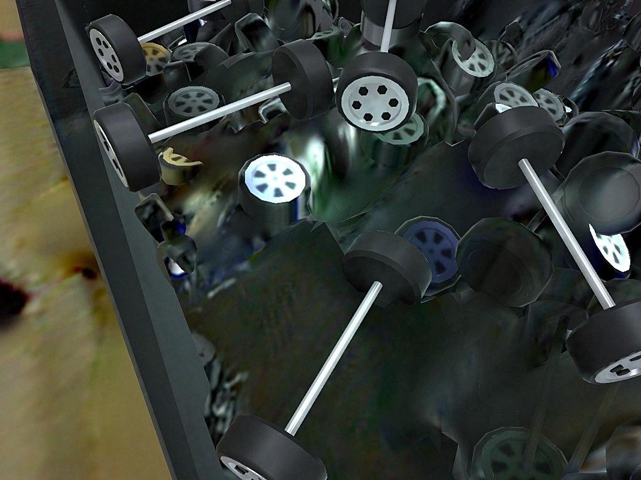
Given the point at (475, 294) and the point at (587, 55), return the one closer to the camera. The point at (475, 294).
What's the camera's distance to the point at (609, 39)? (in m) 0.279m.
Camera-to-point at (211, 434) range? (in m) 0.124m.
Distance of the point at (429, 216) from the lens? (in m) 0.135m.
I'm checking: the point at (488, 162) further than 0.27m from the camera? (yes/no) No.
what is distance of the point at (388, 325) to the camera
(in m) 0.116m.
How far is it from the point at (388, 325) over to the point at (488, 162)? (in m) 0.042m.
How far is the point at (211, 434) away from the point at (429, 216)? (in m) 0.076m.
